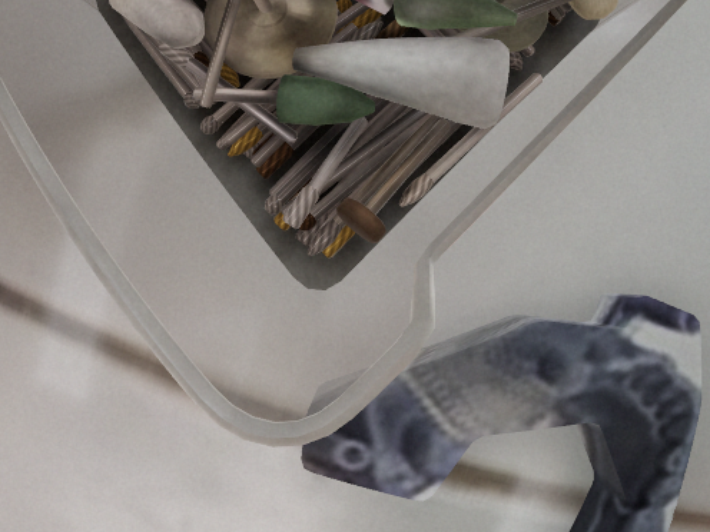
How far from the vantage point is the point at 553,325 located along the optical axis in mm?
77

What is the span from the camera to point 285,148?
85mm

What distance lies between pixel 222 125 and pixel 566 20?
0.071 metres

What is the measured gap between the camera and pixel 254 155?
0.274ft

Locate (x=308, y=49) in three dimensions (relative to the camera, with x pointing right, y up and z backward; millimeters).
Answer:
(-8, 34, -75)

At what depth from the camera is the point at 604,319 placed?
0.085m

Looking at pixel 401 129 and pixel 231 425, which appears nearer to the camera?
pixel 231 425

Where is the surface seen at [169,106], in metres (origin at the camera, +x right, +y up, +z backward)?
(-0.036, 0.030, -0.091)

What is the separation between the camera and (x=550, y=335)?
77 mm

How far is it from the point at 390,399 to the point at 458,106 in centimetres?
4.6

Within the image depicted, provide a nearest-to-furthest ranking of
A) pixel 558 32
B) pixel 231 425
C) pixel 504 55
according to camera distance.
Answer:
1. pixel 231 425
2. pixel 504 55
3. pixel 558 32

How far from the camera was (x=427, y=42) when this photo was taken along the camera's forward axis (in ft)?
0.232

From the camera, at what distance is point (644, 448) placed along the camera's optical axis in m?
0.075

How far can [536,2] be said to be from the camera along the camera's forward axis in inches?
2.97

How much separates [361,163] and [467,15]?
31mm

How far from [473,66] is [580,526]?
0.291 ft

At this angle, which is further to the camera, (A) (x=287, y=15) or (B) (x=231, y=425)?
(A) (x=287, y=15)
